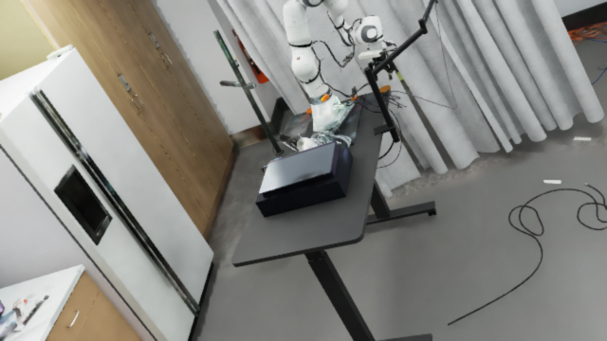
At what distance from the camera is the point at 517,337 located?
2796 millimetres

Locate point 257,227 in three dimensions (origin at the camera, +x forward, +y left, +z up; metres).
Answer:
(2.774, 0.204, -0.254)

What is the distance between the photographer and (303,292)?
3642 mm

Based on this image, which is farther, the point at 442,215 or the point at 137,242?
the point at 442,215

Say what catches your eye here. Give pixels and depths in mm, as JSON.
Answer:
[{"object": "tall wooden cabinet", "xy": [171, 96], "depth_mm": 4562}, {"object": "laptop", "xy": [317, 159], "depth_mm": 2746}, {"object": "brown kitchen cabinet", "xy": [74, 317], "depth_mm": 3006}, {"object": "black box", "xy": [274, 202], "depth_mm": 2752}]

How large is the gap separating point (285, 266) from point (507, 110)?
1660mm

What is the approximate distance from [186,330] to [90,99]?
1.406 meters

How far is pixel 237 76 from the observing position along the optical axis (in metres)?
3.037

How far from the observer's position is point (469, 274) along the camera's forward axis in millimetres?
3214

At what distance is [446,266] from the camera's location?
10.905 feet

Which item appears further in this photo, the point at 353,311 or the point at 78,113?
the point at 78,113

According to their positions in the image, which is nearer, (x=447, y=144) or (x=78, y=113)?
(x=78, y=113)

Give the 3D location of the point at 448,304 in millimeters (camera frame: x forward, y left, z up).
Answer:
(3114, -720, -668)

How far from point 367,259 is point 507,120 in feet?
3.839

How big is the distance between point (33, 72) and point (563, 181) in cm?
294.7

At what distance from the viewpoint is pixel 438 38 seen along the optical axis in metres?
3.485

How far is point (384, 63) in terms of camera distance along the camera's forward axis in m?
2.873

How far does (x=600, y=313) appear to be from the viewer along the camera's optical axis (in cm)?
271.7
